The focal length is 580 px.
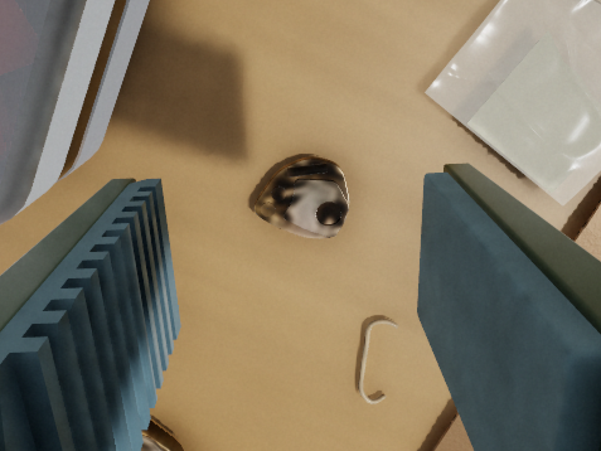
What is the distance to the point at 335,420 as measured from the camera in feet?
0.515

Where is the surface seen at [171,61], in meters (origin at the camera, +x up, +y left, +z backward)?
(0.035, 0.027, -0.123)

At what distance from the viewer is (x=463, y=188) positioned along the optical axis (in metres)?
0.073

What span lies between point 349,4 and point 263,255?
0.192 feet

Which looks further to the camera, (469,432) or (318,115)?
(318,115)

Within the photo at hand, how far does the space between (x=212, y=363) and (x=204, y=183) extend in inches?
1.93

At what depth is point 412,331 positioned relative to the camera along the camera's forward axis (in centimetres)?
14.8

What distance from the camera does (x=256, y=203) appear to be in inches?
5.19

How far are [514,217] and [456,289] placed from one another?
0.011m

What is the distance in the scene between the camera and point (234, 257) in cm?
14.0

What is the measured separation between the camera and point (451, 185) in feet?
0.245

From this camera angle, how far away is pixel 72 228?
6.3 cm

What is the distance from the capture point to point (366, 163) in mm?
132

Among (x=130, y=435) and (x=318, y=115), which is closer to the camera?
(x=130, y=435)

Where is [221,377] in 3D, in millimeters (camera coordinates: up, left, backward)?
(-40, 21, -152)
